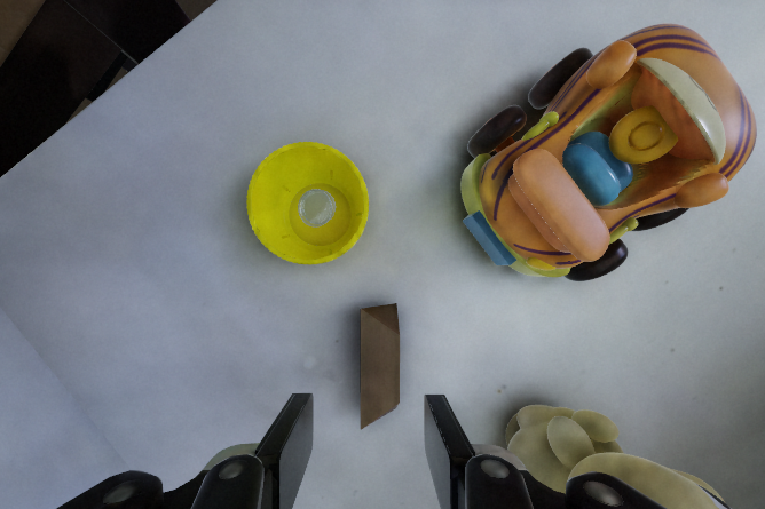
Q1. Width across the flat clear glass drop, please. Roughly is fine.
A1. 2 centimeters

Q2. Tell me the distance between the camera and the yellow cup seen at (348, 189). Roughly is fine.
A2. 17 centimeters

Q3. Work out how far the orange toy car seen at (669, 94) is from the flat clear glass drop seen at (318, 213). Roughly is fine.
A3. 15 centimeters

